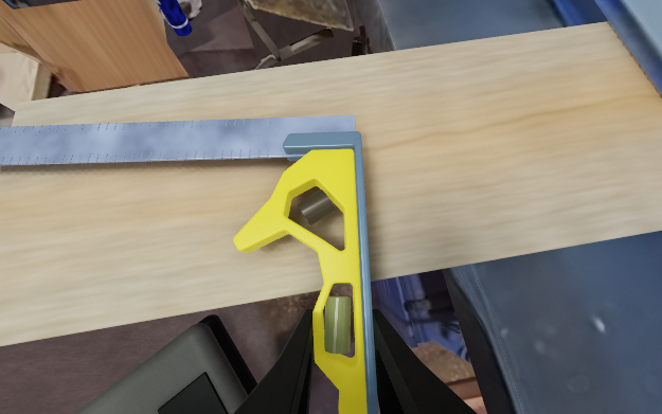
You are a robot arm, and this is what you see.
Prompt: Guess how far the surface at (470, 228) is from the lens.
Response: approximately 5.5 inches

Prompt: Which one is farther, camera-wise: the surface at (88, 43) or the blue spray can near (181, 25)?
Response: the surface at (88, 43)

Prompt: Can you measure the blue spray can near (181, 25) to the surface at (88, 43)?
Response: approximately 22.6 inches

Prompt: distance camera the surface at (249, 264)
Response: approximately 5.2 inches

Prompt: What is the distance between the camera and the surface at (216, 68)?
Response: approximately 41.9 inches

